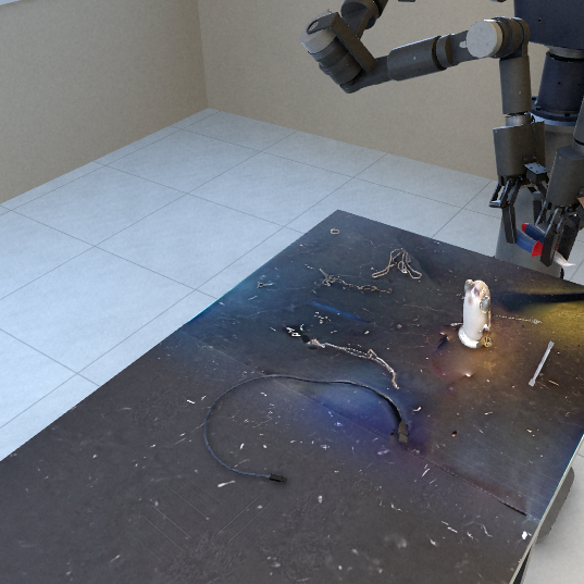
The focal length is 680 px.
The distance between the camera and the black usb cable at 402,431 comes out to 100.7 cm.
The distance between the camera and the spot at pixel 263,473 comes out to 96.3 cm.
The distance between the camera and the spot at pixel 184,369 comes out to 114.8 cm.
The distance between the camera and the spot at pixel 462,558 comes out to 84.7 cm.
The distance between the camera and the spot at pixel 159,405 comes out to 107.9 cm.
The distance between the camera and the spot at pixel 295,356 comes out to 116.8 cm.
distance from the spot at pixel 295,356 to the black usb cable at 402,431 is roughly 24.5 cm
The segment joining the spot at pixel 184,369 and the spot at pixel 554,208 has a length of 64.9 cm.
